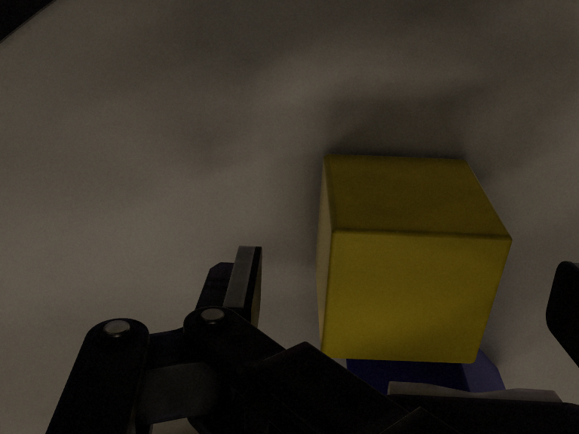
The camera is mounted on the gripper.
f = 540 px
* **closer to camera (the yellow block at (386,216) vs the spot at (540,329)):** yellow block at (386,216)
* **measured depth of the spot at (330,64) (mm):** 171
* **lens-to-spot at (65,90) distance (mm):** 177
